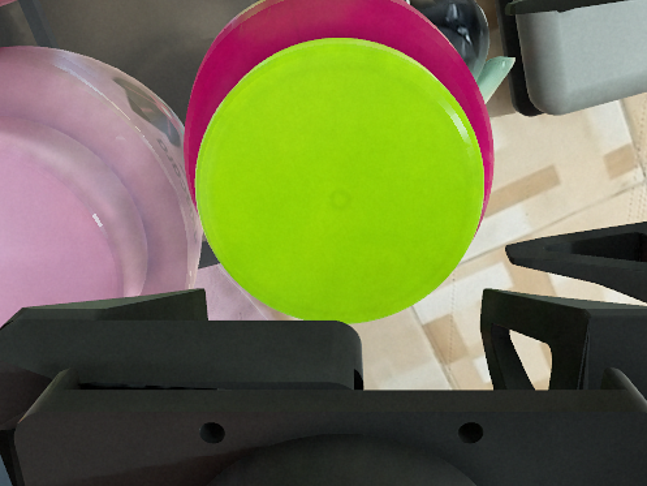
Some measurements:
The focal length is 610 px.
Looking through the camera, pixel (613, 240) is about 256 millimetres away.
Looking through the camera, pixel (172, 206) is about 224 millimetres away.
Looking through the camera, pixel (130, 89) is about 256 millimetres away.
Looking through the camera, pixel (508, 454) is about 94 millimetres away.
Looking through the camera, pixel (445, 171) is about 178 millimetres away.
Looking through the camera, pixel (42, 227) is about 190 millimetres away.
